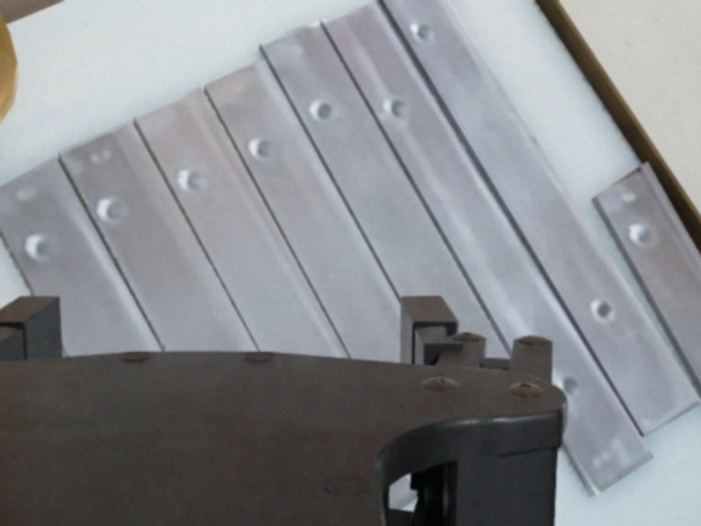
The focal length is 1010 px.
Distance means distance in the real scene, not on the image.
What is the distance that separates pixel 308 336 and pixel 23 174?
127 millimetres

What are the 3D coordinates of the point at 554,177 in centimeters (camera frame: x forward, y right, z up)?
(43.8, 8.8, 3.7)

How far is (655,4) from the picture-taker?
0.47 metres

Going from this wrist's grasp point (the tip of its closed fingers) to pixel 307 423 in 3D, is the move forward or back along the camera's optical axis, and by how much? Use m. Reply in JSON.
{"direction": "back", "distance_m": 0.077}

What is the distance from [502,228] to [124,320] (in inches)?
6.32

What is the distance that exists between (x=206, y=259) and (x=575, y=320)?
0.509 ft

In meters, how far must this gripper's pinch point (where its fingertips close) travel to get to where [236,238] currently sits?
0.22

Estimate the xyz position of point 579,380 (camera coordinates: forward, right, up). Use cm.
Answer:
(41.6, 9.4, -4.8)

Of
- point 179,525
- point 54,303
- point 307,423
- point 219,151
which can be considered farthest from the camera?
point 219,151

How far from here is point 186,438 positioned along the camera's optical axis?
100mm

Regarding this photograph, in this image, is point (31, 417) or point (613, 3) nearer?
point (31, 417)

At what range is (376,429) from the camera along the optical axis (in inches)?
4.06

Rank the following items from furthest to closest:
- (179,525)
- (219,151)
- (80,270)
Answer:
(219,151)
(80,270)
(179,525)

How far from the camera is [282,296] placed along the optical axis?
1.304ft

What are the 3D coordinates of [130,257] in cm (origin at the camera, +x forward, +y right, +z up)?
(38.8, -8.5, 0.2)

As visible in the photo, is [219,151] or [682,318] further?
[682,318]

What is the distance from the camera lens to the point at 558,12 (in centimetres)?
45.4

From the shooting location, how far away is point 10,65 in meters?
0.33

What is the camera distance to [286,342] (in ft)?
1.29

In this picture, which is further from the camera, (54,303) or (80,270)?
(80,270)

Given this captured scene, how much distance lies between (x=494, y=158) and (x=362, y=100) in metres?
0.06

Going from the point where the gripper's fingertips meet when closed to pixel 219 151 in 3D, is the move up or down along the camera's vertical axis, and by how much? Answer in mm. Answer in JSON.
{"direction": "up", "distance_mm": 60}

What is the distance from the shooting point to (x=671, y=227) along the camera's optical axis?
17.49 inches

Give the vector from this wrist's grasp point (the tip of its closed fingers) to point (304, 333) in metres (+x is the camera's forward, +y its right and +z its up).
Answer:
(0.214, 0.004, -0.012)

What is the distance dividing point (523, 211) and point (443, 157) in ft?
0.14

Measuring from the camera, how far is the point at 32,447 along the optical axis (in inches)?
3.82

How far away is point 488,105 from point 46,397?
351 millimetres
